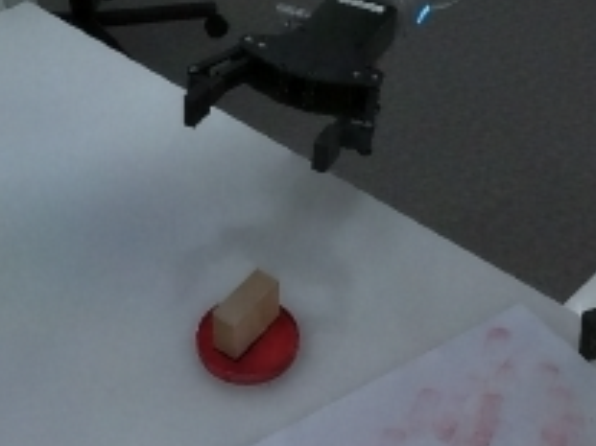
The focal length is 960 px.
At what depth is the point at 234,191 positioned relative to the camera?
2.372ft

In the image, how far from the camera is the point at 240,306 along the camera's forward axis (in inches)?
22.82

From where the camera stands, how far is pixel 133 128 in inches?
30.90

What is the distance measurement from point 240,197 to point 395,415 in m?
0.216

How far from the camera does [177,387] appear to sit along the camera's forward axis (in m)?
0.591

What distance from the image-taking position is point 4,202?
0.718 metres

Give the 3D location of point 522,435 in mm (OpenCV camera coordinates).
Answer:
(121, 114, 563)

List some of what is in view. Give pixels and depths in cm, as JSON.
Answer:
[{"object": "tan rectangular block", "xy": [234, 320], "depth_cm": 57.2}]

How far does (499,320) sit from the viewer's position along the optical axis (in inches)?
24.57

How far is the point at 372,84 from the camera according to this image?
20.86 inches

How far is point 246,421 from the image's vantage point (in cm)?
57.2

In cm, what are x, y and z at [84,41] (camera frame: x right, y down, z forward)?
(-20.3, -17.2, 88.9)
